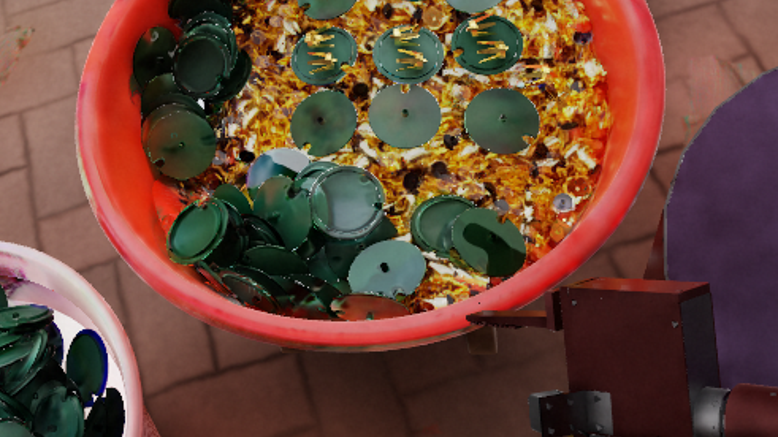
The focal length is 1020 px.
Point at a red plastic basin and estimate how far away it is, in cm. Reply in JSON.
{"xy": [99, 127], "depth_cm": 109.5}
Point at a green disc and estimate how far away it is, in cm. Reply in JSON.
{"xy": [509, 117], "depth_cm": 106.6}
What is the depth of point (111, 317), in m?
1.012
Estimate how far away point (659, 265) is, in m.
1.053
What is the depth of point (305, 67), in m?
1.147
